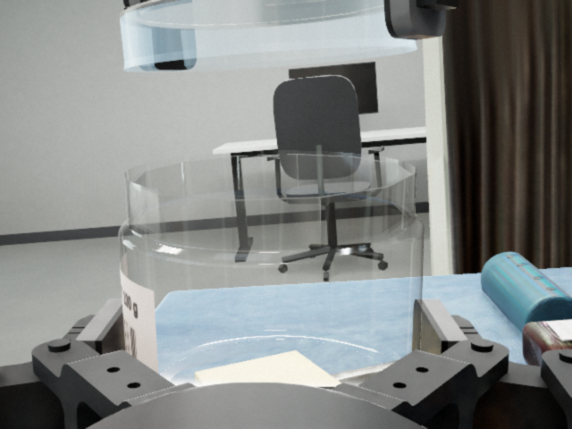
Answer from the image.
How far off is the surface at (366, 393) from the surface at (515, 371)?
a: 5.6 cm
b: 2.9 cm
a: 5.6 cm
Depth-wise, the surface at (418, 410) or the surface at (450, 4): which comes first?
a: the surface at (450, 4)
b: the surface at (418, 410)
b: the surface at (418, 410)
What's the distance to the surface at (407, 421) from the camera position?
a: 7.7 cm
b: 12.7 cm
a: 7.7 cm
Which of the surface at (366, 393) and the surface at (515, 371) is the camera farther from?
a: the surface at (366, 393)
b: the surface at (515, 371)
b: the surface at (515, 371)
